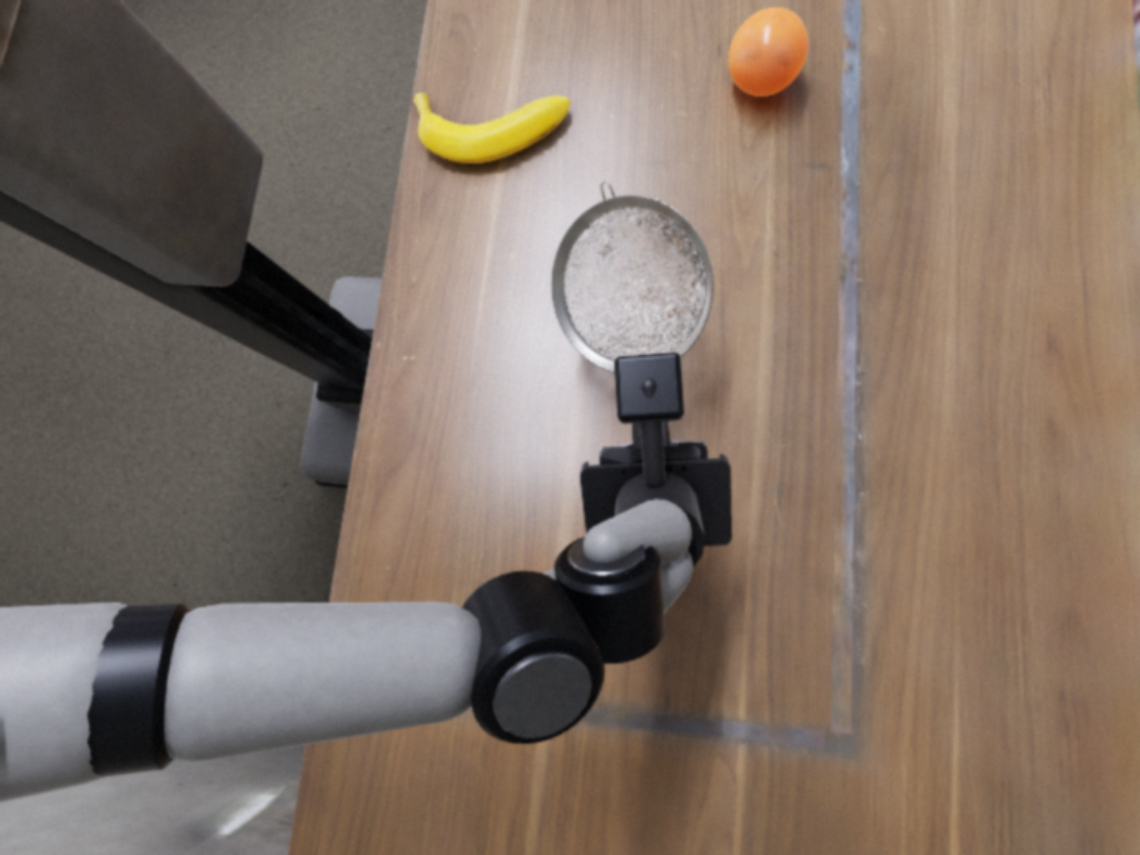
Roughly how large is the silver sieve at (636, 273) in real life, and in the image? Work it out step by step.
True size ≈ 14.2 cm
Edge pixels: (592, 363), (670, 207)
Size in pixels = √((670 - 592)² + (363 - 207)²) = 174 px
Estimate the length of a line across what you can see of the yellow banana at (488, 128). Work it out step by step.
True size ≈ 14.1 cm
Edge pixels: (418, 128), (553, 129)
Size in pixels = √((553 - 418)² + (129 - 128)²) = 135 px
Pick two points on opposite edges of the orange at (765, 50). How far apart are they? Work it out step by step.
True size ≈ 7.2 cm
Edge pixels: (735, 35), (801, 68)
Size in pixels = √((801 - 735)² + (68 - 35)²) = 74 px
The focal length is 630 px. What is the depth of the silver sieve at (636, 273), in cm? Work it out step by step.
Depth = focal length · true size / size in pixels = 630 · 14.2 / 174 = 51.4 cm
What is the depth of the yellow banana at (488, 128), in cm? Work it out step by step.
Depth = focal length · true size / size in pixels = 630 · 14.1 / 135 = 65.8 cm
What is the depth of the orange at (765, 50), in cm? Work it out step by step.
Depth = focal length · true size / size in pixels = 630 · 7.2 / 74 = 61.3 cm
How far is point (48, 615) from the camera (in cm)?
23.9
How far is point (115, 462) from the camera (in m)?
1.61
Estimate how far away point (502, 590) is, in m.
0.31
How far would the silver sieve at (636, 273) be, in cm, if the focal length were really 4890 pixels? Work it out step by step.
Depth = focal length · true size / size in pixels = 4890 · 14.2 / 174 = 399.1 cm
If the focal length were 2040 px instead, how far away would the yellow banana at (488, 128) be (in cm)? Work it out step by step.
Depth = focal length · true size / size in pixels = 2040 · 14.1 / 135 = 213.1 cm
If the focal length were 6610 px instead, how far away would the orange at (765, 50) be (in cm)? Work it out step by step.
Depth = focal length · true size / size in pixels = 6610 · 7.2 / 74 = 643.1 cm
